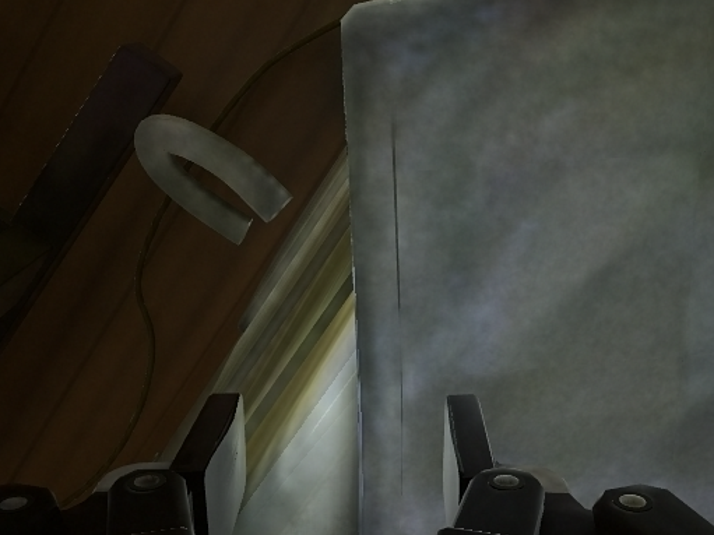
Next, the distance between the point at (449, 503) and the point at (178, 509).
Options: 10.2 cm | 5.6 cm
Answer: 5.6 cm
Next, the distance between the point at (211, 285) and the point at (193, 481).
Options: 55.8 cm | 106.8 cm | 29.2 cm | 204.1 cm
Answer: 106.8 cm
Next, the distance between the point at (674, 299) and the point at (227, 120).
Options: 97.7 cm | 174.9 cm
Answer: 97.7 cm
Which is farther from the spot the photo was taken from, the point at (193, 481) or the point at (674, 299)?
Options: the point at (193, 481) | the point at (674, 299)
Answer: the point at (674, 299)
